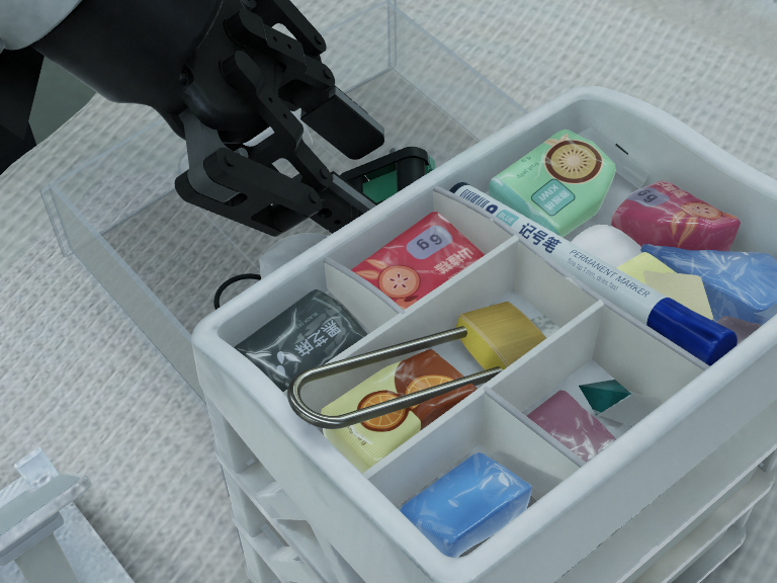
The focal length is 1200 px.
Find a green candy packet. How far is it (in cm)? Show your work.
Position in the image: (581, 185)
Edges: (541, 144), (592, 216)
Size in pixels = sqrt((592 - 541)**2 + (216 - 144)**2) = 88 px
Actual size ~ 3.9 cm
Depth = focal length * actual size / size in pixels = 1200 * 3.9 / 88 = 53.2 cm
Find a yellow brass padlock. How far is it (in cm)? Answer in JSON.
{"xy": [484, 340], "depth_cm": 45.3}
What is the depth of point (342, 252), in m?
0.48
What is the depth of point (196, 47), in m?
0.46
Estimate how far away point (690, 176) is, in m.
0.50
